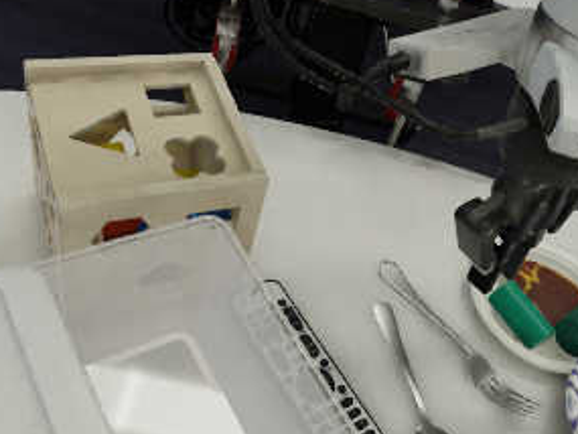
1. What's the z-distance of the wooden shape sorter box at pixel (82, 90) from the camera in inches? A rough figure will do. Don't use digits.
Twenty-one inches.
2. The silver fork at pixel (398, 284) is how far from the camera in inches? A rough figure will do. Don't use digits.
Twenty-five inches.
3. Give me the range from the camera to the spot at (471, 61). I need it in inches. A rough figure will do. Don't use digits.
Seventeen inches.
